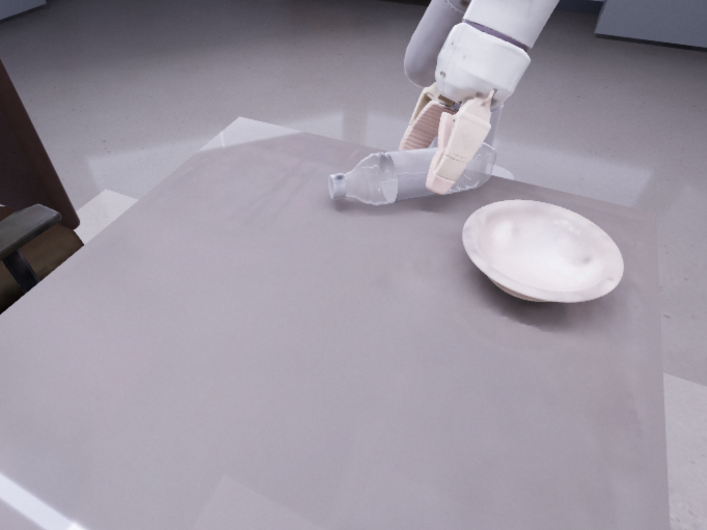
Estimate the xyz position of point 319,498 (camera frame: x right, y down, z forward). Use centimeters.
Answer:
(-2.7, 17.5, 33.5)

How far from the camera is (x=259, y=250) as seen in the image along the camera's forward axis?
0.522 meters

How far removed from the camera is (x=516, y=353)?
446 millimetres

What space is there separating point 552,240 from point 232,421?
0.393 metres

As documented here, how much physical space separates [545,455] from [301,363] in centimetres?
21.1

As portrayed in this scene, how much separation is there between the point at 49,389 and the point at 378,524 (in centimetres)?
30.4

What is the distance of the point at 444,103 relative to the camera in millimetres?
578

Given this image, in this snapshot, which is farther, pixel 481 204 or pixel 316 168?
pixel 316 168

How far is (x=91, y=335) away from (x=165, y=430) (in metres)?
0.137

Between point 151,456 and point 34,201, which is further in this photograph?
point 34,201

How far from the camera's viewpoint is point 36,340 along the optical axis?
0.410 m

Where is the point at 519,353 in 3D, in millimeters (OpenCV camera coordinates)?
(151, 83, 446)

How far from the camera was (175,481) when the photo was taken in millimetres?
332

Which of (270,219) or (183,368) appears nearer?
(183,368)

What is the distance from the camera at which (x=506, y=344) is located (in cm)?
45.2

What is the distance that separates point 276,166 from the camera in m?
0.648

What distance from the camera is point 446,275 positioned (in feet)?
1.683
